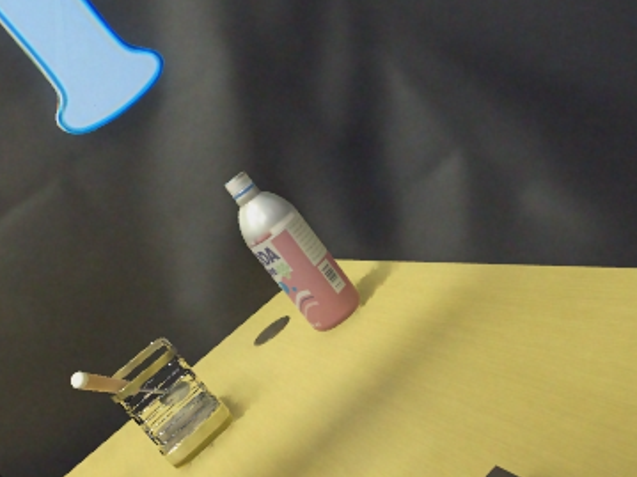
[request] Which of these two is further from the camera: the silver wire basket at <208, 426>, the surface at <15, 344>?
[reply] surface at <15, 344>
[request] What's the depth to the surface at <330, 100>? Give it in millimeters. Digits only.
[reply] 1102
[request] Calculate the distance from the surface at <401, 362> to the silver wire basket at <208, 426>. Give it in millimeters. Digits only.
[reply] 233
[request] Quick one: depth of the surface at <451, 192>? Give it in millimeters. Digits only.
[reply] 1153
[request] how far away is the surface at <330, 100> from the surface at <15, 344>
Give it in millimeters. Digits only.
[reply] 591
